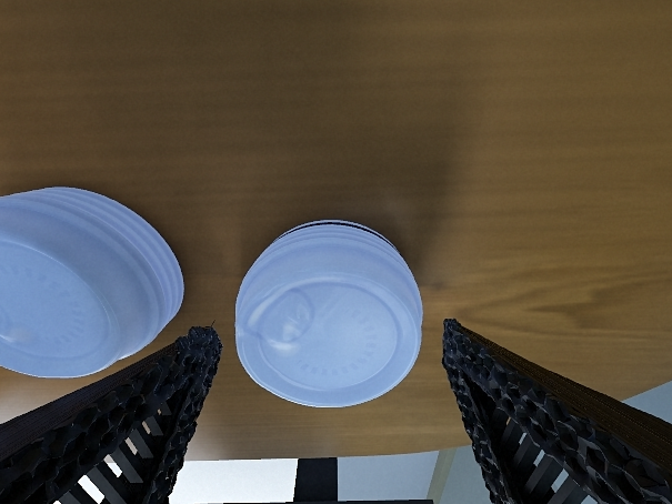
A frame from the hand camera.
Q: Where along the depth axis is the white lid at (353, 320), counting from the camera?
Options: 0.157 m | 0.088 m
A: 0.088 m
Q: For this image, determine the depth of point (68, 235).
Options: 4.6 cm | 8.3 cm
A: 8.3 cm
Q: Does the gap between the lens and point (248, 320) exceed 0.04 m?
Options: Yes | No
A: Yes
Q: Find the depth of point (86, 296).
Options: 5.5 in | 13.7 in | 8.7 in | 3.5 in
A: 3.5 in
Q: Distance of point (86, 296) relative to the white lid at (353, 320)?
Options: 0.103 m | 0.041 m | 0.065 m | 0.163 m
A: 0.103 m
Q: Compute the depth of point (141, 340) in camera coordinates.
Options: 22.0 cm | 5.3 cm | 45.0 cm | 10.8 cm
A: 10.8 cm
